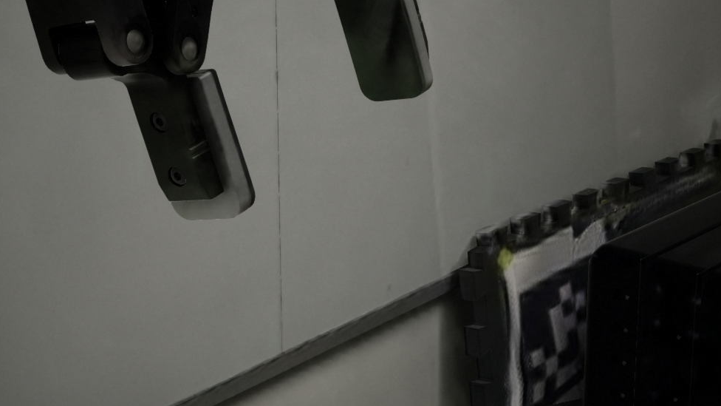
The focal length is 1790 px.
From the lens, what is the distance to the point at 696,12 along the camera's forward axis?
2403mm

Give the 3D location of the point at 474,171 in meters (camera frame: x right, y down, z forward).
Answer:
(0.131, -0.036, 2.056)

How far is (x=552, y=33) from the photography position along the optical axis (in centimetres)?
213.0

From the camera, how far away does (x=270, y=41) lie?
1730 millimetres

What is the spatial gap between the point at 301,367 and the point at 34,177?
1.536 ft

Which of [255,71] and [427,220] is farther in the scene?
[427,220]

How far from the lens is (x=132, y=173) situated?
161.7cm

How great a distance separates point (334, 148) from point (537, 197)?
0.415 m

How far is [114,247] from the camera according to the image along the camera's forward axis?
5.309ft

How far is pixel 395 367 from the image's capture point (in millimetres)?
2031

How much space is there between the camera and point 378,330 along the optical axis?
6.531ft

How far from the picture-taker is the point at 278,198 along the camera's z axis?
1.787 metres

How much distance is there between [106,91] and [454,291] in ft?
2.145

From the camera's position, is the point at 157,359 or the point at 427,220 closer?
the point at 157,359

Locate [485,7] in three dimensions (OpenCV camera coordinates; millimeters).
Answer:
(140, -219, 2008)

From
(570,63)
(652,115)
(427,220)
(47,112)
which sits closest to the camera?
(47,112)

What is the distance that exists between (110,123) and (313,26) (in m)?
0.281

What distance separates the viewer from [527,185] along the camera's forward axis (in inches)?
84.75

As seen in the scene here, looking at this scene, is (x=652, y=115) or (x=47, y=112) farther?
(x=652, y=115)

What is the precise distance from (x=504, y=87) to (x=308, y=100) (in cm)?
35.3

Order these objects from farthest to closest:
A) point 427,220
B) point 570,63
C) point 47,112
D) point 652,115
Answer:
1. point 652,115
2. point 570,63
3. point 427,220
4. point 47,112

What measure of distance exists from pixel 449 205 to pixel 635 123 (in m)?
0.412

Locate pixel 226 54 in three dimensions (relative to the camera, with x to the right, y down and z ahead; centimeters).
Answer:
(-12.6, -14.0, 168.5)
